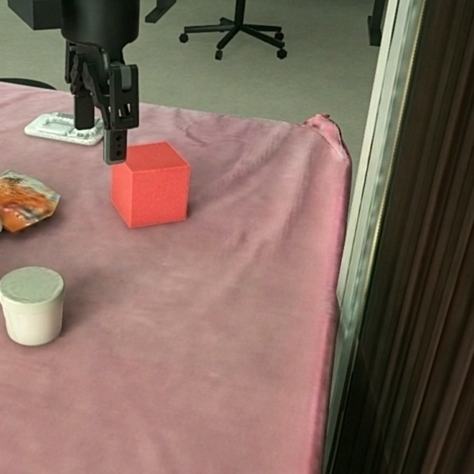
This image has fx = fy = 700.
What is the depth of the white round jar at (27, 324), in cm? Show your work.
Real span ≈ 4.7 cm
Edge pixels: (6, 326), (61, 322)
Span in the image = √((61 - 6)² + (326 - 322)²) = 55 px
Depth = focal length · real span / span in the image = 700 · 4.7 / 55 = 59.8 cm
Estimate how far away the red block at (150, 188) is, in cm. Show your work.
Real span ≈ 9.6 cm
Edge pixels: (145, 143), (155, 224)
Span in the image = √((155 - 145)² + (224 - 143)²) = 82 px
Depth = focal length · real span / span in the image = 700 · 9.6 / 82 = 82.0 cm
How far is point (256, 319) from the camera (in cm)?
65.3
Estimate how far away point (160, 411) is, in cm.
54.6
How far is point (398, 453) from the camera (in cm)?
55.8
